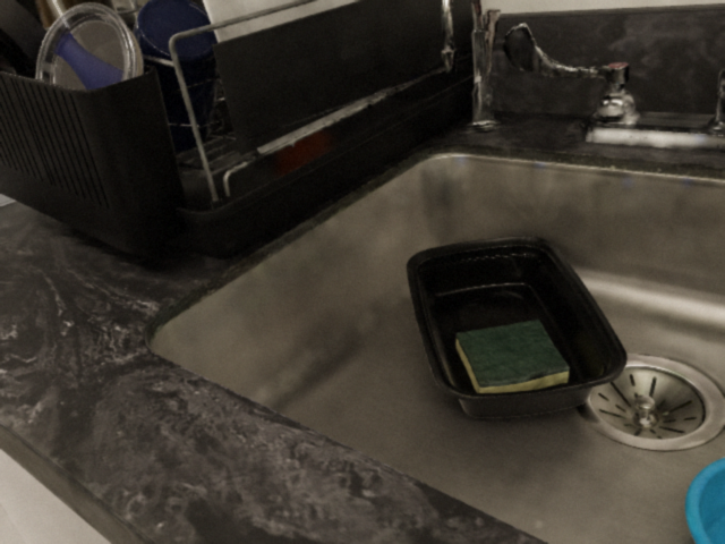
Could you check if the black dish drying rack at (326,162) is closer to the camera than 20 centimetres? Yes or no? no
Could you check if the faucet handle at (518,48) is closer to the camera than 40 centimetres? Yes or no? no
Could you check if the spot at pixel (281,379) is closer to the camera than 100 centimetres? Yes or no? yes
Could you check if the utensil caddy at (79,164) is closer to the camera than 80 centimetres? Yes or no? yes
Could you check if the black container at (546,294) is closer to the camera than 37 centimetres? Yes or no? no
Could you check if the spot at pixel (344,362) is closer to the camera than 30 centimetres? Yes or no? no
